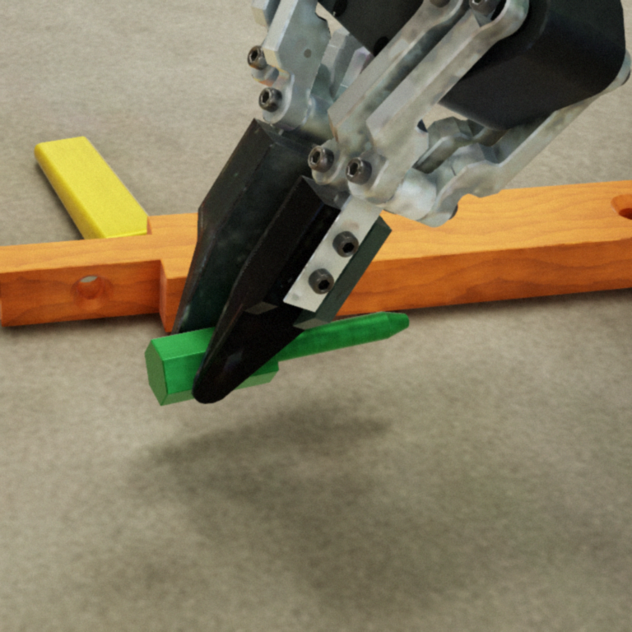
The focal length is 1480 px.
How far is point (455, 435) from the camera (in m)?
0.37
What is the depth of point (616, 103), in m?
0.53
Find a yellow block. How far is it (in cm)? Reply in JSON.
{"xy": [80, 187], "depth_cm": 43.4}
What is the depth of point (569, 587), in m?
0.34
